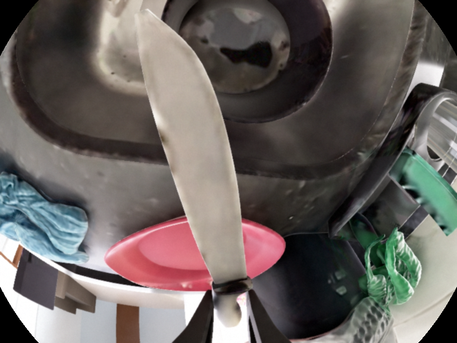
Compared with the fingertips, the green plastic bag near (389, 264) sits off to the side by 159 mm right.
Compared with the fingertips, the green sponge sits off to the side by 126 mm right.
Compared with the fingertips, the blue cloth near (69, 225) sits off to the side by 135 mm left.
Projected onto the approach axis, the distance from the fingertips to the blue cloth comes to 23 mm.
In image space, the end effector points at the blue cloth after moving up.
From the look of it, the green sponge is 74 mm from the camera.
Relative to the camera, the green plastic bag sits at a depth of 105 mm.
